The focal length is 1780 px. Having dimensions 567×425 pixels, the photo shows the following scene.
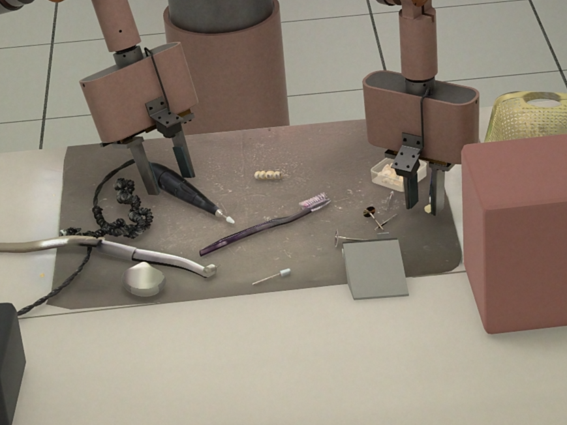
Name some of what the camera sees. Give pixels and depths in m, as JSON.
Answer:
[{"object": "purple toothbrush", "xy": [312, 205], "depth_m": 2.252}, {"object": "silver rotary handpiece", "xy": [112, 251], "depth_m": 2.177}, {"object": "black rotary handpiece", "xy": [178, 184], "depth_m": 2.281}]

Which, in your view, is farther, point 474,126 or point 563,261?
point 474,126

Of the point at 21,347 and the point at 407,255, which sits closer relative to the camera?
the point at 21,347

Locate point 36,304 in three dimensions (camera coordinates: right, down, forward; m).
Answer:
(-0.291, 0.108, 2.096)

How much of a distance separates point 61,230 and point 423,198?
457 millimetres

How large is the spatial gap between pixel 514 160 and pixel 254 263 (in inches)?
14.18

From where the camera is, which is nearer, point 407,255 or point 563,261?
point 563,261

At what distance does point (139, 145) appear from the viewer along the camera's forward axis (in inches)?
88.88

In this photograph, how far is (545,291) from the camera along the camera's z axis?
6.431 ft

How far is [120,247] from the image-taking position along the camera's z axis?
2175 millimetres

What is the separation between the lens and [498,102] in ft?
7.509

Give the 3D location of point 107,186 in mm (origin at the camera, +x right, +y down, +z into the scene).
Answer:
(-230, -35, 2340)

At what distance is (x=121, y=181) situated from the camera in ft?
7.538

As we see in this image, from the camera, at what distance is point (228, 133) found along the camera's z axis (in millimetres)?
2437

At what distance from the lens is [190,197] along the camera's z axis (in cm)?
226.5

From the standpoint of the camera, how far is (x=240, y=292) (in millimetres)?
2102

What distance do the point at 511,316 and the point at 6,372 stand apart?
1.825ft

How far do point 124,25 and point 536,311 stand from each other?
0.641 metres
